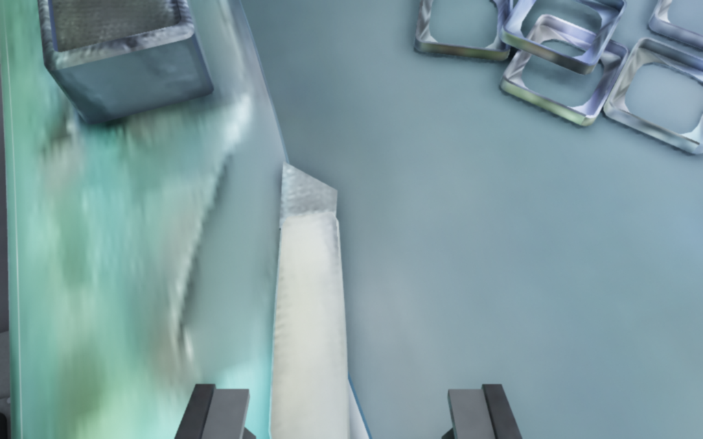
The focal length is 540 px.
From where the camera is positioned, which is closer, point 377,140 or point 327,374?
point 327,374

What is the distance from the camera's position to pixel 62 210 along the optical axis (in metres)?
0.20

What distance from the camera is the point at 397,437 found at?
0.555 feet

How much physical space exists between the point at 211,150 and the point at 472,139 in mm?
104

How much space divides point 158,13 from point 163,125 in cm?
4.2

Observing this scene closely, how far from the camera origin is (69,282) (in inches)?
7.43

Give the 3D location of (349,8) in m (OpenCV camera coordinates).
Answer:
(-0.001, -0.097, 0.251)

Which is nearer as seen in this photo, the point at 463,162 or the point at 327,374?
the point at 327,374

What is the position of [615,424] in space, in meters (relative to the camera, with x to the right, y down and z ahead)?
(0.083, 0.064, 0.170)

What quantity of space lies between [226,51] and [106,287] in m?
0.11

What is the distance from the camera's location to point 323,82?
0.23 meters

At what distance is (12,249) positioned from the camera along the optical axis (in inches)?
7.68

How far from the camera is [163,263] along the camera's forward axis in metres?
0.19

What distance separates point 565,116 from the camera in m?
0.22

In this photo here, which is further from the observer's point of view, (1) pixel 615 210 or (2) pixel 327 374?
(1) pixel 615 210

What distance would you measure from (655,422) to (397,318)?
8.6 centimetres

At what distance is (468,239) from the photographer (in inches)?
7.83
